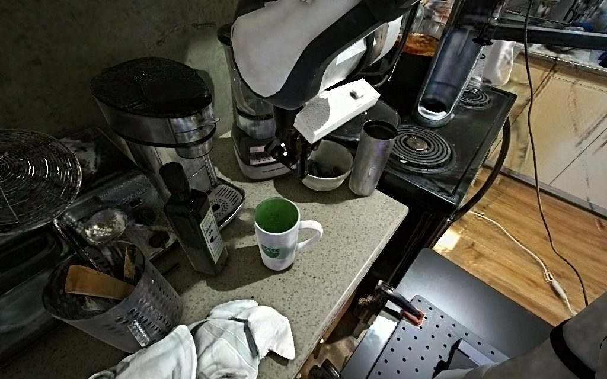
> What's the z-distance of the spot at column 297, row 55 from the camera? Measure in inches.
8 in
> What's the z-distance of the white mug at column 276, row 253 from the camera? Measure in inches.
20 in
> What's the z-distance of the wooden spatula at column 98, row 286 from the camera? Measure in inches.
12 in
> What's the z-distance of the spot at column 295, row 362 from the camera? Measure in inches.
18 in
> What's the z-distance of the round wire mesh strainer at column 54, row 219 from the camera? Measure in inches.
15 in
